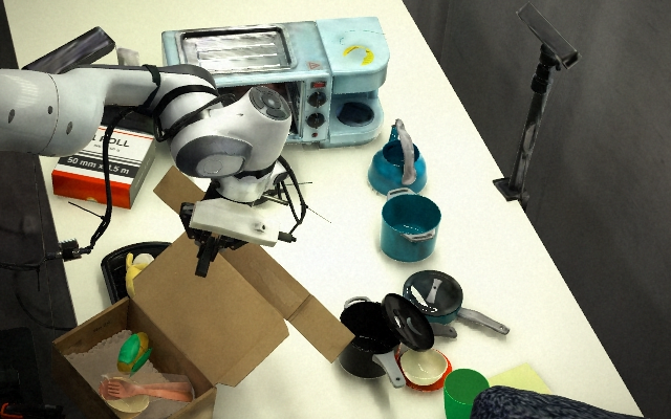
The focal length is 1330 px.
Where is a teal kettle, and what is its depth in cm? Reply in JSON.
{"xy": [401, 172], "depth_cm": 264.8}
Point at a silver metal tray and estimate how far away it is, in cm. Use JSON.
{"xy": [221, 58], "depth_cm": 265.4}
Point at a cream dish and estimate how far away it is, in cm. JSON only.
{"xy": [412, 368], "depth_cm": 235.9}
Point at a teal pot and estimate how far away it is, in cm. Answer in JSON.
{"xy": [418, 221], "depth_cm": 261.4}
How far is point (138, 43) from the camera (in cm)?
299.5
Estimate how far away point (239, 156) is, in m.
1.909
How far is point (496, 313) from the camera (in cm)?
247.7
